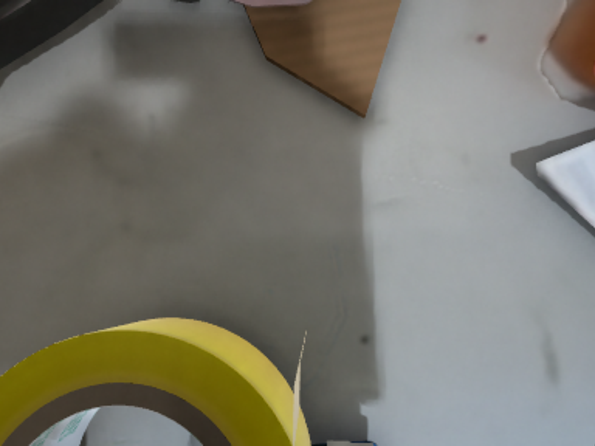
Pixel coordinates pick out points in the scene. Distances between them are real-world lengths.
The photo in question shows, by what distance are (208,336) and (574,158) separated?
0.178 m

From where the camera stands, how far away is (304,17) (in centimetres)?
20.8

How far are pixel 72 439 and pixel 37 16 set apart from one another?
0.585ft

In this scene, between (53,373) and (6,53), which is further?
(6,53)

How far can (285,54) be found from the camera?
206 mm

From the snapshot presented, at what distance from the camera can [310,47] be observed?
20.6 centimetres

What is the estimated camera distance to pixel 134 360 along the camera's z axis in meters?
0.133

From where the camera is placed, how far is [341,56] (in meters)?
0.204

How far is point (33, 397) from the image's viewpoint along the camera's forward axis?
13.3 centimetres

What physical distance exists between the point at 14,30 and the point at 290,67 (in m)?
0.122

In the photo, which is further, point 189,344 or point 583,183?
point 583,183

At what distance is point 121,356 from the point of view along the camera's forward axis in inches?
5.27

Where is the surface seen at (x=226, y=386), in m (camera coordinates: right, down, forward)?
(-0.022, 0.052, 0.131)

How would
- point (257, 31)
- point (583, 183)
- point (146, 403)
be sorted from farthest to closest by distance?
point (257, 31) → point (583, 183) → point (146, 403)

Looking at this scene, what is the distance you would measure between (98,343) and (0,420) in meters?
0.038

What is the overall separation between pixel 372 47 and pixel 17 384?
20.3cm

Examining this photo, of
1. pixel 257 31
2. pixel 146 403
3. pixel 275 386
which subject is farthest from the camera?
pixel 257 31

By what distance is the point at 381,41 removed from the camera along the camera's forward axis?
20.5cm

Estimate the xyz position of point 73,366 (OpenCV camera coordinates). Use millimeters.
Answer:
(-73, 46, 134)

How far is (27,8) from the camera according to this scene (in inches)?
6.86

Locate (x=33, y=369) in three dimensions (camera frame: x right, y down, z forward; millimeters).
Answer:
(-86, 48, 135)

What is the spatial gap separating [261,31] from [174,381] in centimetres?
16.8

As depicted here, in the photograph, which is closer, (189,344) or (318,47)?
(189,344)
